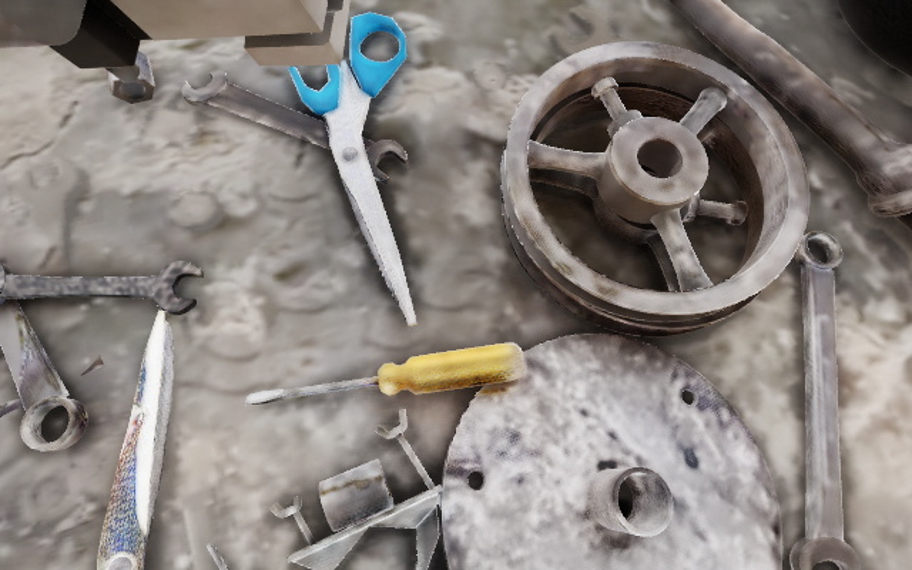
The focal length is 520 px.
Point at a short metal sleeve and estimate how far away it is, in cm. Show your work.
Pixel: (371, 483)
Opposite edges: (323, 508), (387, 482)
Apparent size = √((387 - 323)² + (508 - 482)²) = 69 px
Physical size ≈ 2.7 cm
Distance from the camera = focal length × physical size / apparent size = 520 × 2.7 / 69 = 20.3 cm
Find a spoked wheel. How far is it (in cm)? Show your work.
Pixel: (636, 144)
Opposite edges: (506, 140), (806, 226)
Apparent size = √((806 - 506)² + (226 - 140)²) = 312 px
Physical size ≈ 14.7 cm
Distance from the camera = focal length × physical size / apparent size = 520 × 14.7 / 312 = 24.5 cm
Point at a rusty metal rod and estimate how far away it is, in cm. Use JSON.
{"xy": [770, 60], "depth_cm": 30.5}
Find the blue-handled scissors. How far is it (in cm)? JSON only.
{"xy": [344, 94], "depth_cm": 29.0}
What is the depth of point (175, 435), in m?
0.231
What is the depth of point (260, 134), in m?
0.287
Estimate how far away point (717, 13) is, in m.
0.323
